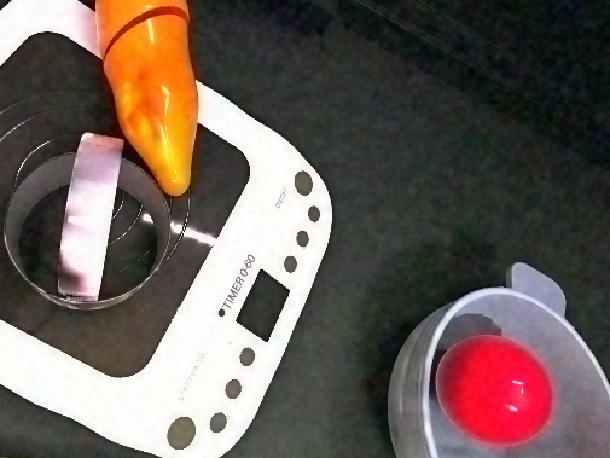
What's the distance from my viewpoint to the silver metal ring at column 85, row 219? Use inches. about 4.5 inches
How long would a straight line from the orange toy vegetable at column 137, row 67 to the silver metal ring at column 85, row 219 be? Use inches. about 3.2 inches
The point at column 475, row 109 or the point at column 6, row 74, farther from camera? the point at column 475, row 109
